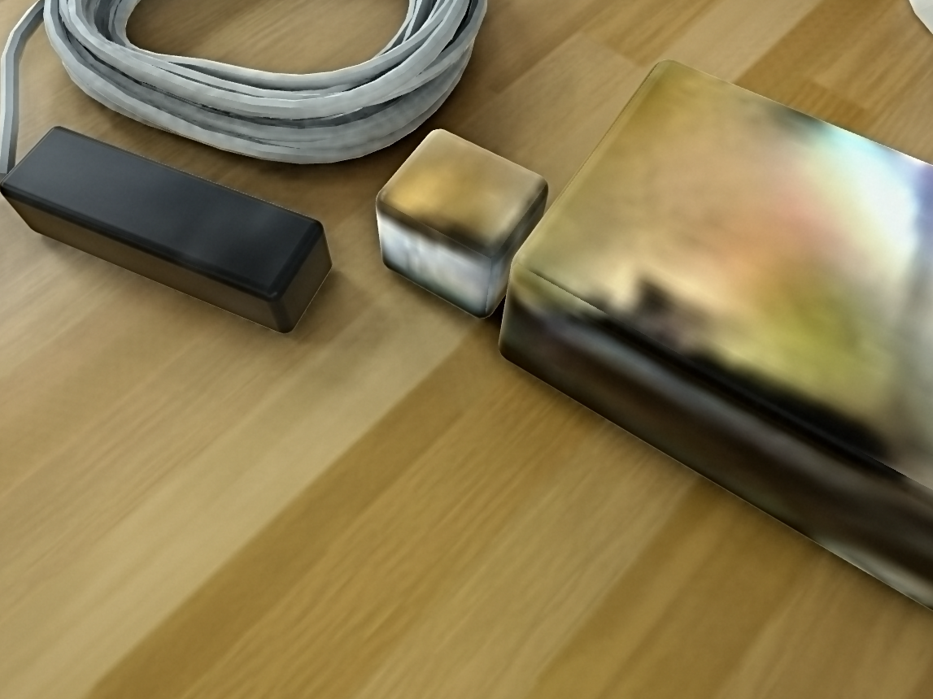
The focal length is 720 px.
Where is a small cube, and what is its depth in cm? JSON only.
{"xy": [459, 213], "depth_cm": 16.6}
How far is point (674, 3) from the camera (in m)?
0.243
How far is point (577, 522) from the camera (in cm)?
16.2
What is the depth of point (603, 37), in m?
0.236
